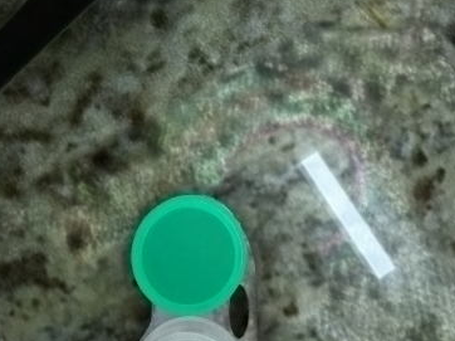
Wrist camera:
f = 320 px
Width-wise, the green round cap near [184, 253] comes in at 3.0 cm.
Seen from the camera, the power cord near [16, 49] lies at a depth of 5.3 cm.
